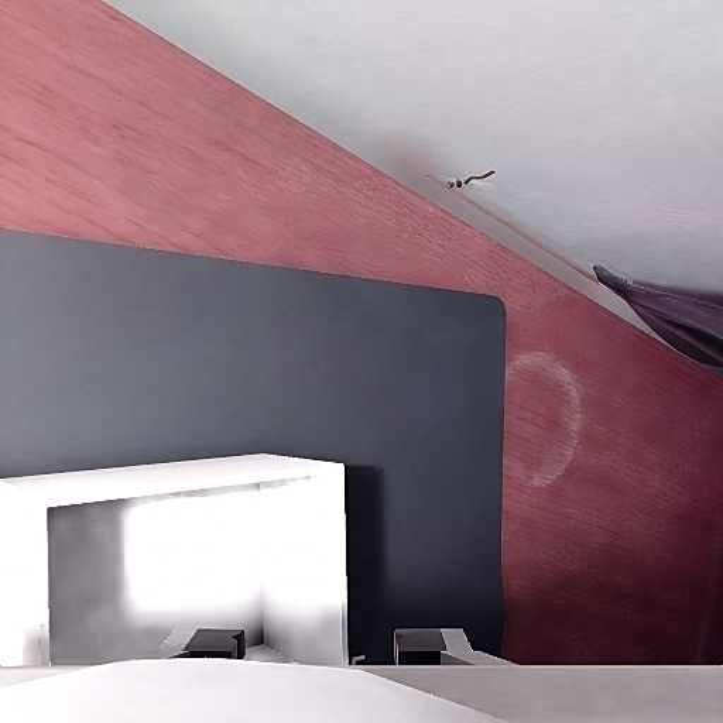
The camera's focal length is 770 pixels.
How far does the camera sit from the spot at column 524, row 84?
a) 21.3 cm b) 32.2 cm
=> b) 32.2 cm
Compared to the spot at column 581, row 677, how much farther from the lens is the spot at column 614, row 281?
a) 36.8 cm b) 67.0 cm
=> a) 36.8 cm
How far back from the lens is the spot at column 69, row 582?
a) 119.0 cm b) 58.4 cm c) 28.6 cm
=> c) 28.6 cm
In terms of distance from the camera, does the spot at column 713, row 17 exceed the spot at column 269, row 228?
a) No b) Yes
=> a) No
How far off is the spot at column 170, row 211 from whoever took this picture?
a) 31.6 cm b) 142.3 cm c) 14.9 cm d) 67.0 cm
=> a) 31.6 cm
